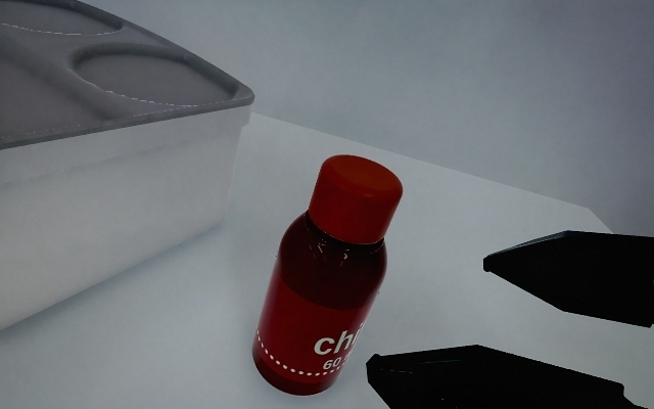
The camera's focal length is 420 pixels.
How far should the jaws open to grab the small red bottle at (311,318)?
approx. 0.041 m
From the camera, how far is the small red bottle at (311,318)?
approx. 0.153 m
